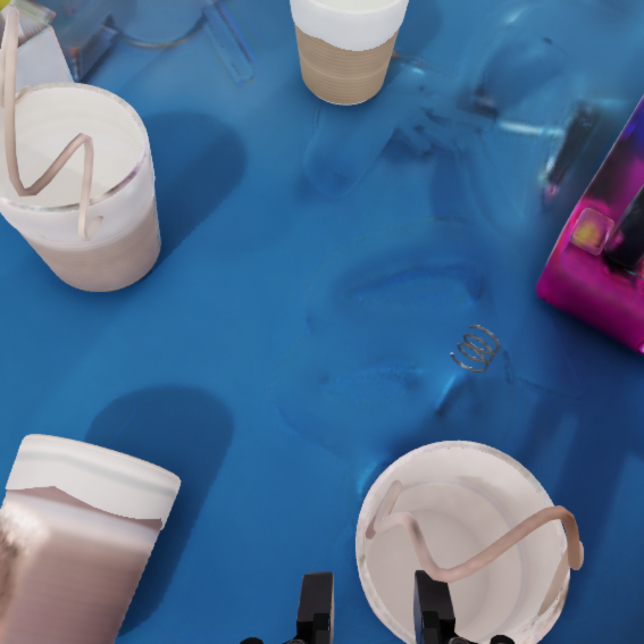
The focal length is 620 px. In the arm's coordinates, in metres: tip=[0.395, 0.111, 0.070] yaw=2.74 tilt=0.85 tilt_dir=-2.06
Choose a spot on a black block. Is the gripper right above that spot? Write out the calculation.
Black block: pixel (643, 230)
Where the gripper would land: (350, 613)
Offset right in the image: about 0.135 m
Offset up in the image: about 0.161 m
Image right, in the arm's axes = (cos(yaw), sin(yaw)) = (cos(2.74), sin(2.74)) = (-0.920, 0.391)
Image up, in the arm's axes = (-sin(yaw), cos(yaw)) = (-0.391, -0.920)
Move = offset right * image right + offset up * image up = 0.135 * (-0.920, 0.391) + 0.161 * (-0.391, -0.920) = (-0.187, -0.095) m
Goal = tip + move = (0.395, 0.111) + (-0.187, -0.095) = (0.208, 0.016) m
Length of the move = sqrt((-0.187)^2 + (-0.095)^2) = 0.210 m
Lined up (within 0.02 m)? 0.210 >= 0.02, so no
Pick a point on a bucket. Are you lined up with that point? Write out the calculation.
Bucket: pixel (77, 158)
Where the gripper would land: (350, 613)
Offset right in the image: about -0.134 m
Offset up in the image: about 0.206 m
Image right, in the arm's axes = (cos(yaw), sin(yaw)) = (cos(2.74), sin(2.74)) = (-0.920, 0.391)
Image up, in the arm's axes = (-sin(yaw), cos(yaw)) = (-0.391, -0.920)
Move = offset right * image right + offset up * image up = -0.134 * (-0.920, 0.391) + 0.206 * (-0.391, -0.920) = (0.043, -0.242) m
Goal = tip + move = (0.395, 0.111) + (0.043, -0.242) = (0.438, -0.131) m
Length of the move = sqrt(0.043^2 + (-0.242)^2) = 0.246 m
Lined up (within 0.02 m)? 0.246 >= 0.02, so no
